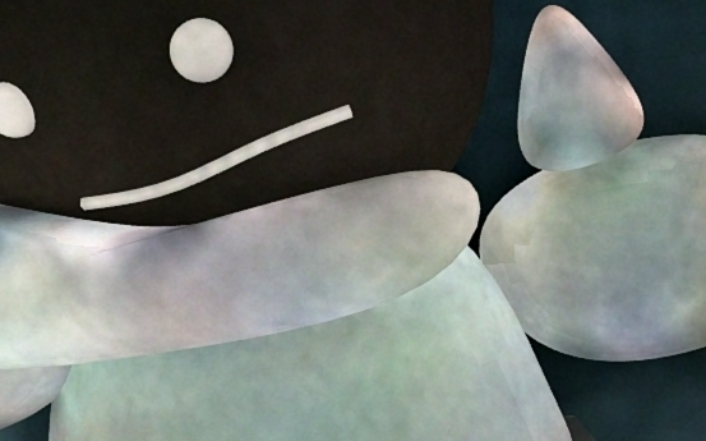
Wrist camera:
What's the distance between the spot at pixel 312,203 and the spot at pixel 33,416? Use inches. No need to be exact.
Straight-line distance, the spot at pixel 312,203 to the spot at pixel 33,416: 4in.
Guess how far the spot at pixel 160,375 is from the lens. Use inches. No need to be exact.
The range from the camera to the spot at pixel 160,375 is 5in.
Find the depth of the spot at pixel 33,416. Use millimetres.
The spot at pixel 33,416 sits 170mm from the camera.
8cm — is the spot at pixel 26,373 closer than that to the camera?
No.
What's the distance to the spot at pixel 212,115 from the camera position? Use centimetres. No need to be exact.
The distance from the camera to the spot at pixel 212,115 is 10cm.
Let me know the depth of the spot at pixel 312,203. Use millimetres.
The range from the camera to the spot at pixel 312,203 is 90mm.
